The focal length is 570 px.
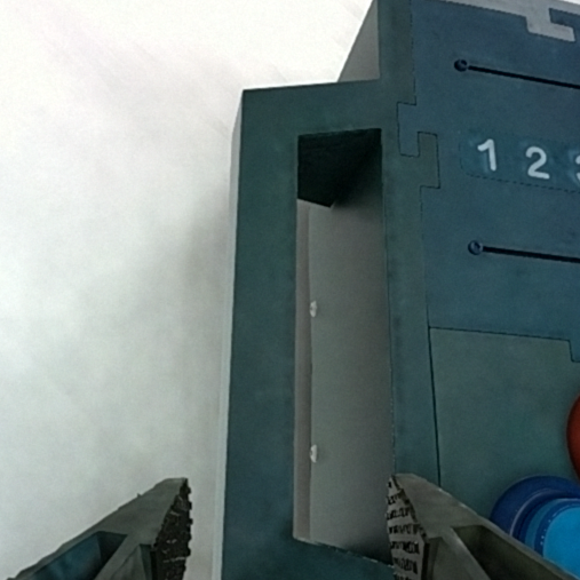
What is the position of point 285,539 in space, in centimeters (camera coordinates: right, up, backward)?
(-0.1, -5.0, -11.2)

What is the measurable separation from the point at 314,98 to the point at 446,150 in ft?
0.12

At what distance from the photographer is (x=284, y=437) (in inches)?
4.68

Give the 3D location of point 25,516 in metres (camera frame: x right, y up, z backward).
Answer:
(-0.085, -0.073, -0.180)

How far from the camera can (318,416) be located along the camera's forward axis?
0.612ft

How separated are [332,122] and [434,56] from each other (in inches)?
1.59

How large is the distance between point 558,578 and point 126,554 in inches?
1.97

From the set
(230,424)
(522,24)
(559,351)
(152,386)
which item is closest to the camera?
(230,424)

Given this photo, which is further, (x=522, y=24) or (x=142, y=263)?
(x=142, y=263)

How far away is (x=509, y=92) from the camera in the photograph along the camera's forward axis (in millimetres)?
166

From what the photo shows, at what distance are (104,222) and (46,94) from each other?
59mm

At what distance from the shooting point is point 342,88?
0.15 metres

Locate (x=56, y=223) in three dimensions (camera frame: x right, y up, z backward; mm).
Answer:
(-87, 24, -215)

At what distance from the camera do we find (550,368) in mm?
139

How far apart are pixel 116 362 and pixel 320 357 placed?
0.07 metres

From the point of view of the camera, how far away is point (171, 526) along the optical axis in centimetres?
8.0

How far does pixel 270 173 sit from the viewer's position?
0.459 feet

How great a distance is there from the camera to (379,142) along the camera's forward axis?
0.15 metres

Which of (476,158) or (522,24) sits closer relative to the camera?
(476,158)

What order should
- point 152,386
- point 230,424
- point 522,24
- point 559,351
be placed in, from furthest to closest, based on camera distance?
point 152,386
point 522,24
point 559,351
point 230,424

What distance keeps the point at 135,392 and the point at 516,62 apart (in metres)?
0.16

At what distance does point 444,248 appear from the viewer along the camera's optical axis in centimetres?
14.3
